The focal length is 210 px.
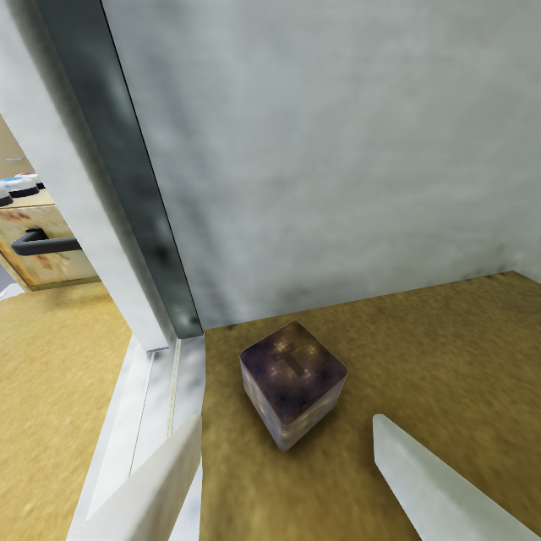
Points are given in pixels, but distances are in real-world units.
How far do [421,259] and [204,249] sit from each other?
0.533ft

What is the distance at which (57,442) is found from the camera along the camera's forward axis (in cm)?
29.8

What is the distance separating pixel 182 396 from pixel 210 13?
167 millimetres

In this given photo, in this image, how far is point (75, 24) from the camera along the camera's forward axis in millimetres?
64

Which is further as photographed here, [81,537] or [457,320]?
[457,320]

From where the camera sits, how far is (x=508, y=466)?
0.310ft

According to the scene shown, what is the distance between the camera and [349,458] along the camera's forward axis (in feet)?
0.32

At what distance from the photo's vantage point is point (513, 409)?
4.43 inches

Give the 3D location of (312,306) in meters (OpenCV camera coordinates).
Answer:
(0.033, 0.028, 0.169)

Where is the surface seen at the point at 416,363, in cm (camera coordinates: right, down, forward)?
(9.0, 5.8, 13.3)

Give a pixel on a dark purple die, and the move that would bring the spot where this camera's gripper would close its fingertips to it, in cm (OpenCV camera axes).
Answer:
(293, 359), offset (0.4, -2.5, 1.2)

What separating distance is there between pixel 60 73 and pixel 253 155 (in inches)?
2.76

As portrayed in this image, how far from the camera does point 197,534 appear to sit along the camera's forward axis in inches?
3.22

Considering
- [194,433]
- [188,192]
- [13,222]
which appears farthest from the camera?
[13,222]

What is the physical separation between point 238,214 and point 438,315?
16.7 centimetres

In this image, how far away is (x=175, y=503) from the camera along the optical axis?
0.197ft

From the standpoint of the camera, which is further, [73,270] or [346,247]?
[73,270]

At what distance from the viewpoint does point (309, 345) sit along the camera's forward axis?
0.336 feet
